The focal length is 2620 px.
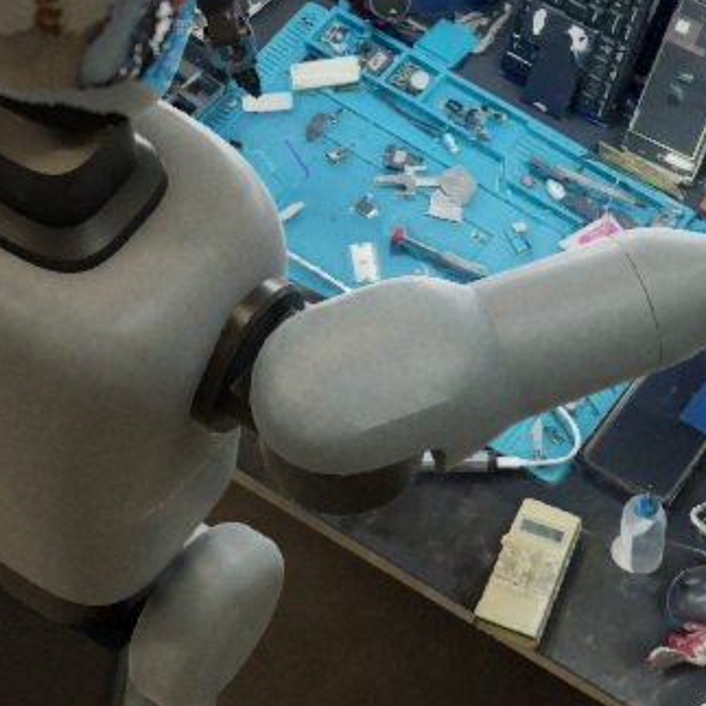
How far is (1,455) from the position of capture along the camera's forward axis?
5.338 ft

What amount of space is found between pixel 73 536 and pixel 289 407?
0.264 metres

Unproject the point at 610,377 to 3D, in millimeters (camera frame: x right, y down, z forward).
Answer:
(154, 14, 1562)

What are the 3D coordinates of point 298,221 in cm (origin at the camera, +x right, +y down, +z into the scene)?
(-4.7, -11.2, 223.3)

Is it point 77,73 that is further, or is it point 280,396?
point 280,396

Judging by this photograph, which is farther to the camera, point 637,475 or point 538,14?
point 538,14

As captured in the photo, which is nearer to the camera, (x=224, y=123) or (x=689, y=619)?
(x=689, y=619)

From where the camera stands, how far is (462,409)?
4.965 ft

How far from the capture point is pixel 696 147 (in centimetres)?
226.0

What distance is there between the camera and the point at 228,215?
5.053 feet

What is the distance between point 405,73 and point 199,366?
0.843 meters

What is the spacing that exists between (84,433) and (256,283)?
0.136m

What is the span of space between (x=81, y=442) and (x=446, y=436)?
221mm

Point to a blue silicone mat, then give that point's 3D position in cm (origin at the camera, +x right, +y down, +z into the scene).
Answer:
[492,158], at (12.2, -16.9, 227.5)

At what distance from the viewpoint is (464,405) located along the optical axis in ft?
4.965

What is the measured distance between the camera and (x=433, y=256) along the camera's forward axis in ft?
7.240

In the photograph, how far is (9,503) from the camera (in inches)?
66.69

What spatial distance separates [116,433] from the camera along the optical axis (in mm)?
1549
